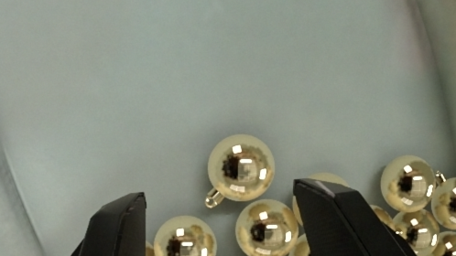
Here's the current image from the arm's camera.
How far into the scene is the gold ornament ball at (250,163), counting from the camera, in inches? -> Approximately 5.8 inches
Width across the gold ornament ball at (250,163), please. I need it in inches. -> Approximately 1.2 inches
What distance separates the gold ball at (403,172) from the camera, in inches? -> Approximately 6.3 inches
